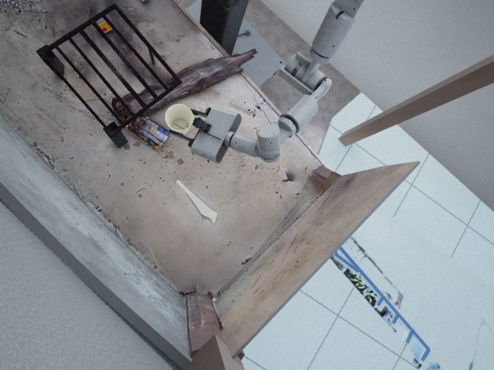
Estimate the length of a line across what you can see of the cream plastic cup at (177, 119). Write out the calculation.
Physical size ~ 8.7 cm
Endpoints: (174, 131), (183, 105)
Size in the image = sqrt((183 - 174)**2 + (131 - 105)**2) = 28 px
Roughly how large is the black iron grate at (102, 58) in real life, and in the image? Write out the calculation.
Physical size ~ 32.4 cm
Endpoints: (75, 27), (146, 110)
Size in the image = sqrt((146 - 75)**2 + (110 - 27)**2) = 109 px
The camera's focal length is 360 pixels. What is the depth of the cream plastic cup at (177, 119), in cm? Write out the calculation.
Distance = focal length * physical size / size in the image = 360 * 8.7 / 28 = 111.9 cm
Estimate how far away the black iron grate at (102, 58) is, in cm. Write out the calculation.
Distance = focal length * physical size / size in the image = 360 * 32.4 / 109 = 107.0 cm
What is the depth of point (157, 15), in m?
1.277
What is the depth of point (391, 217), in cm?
234.3
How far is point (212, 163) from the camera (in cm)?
126.5
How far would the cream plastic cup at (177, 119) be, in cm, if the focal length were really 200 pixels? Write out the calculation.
Distance = focal length * physical size / size in the image = 200 * 8.7 / 28 = 62.1 cm
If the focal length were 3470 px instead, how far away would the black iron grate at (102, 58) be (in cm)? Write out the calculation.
Distance = focal length * physical size / size in the image = 3470 * 32.4 / 109 = 1031.4 cm
